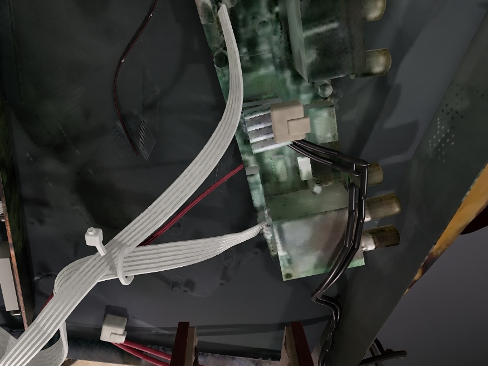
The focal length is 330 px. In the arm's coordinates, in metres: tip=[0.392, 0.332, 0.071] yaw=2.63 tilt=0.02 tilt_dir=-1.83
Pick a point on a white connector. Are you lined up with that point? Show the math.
White connector: pixel (112, 333)
Where the gripper would land: (235, 233)
Gap right in the image ~ -0.071 m
Gap up in the image ~ -0.067 m
Image right, in the arm's axes = (cos(yaw), sin(yaw)) = (cos(2.63), sin(2.63)) = (-0.872, 0.490)
Image up, in the arm's axes = (-sin(yaw), cos(yaw)) = (-0.490, -0.872)
Move = gap right * image right + gap up * image up = -0.071 * (-0.872, 0.490) + (-0.067) * (-0.490, -0.872) = (0.095, 0.024) m
Goal = tip + move = (0.392, 0.332) + (0.095, 0.024) = (0.487, 0.356) m
Length of the move = sqrt(0.095**2 + 0.024**2) = 0.098 m
Lined up (within 0.02 m)? 0.098 >= 0.02, so no
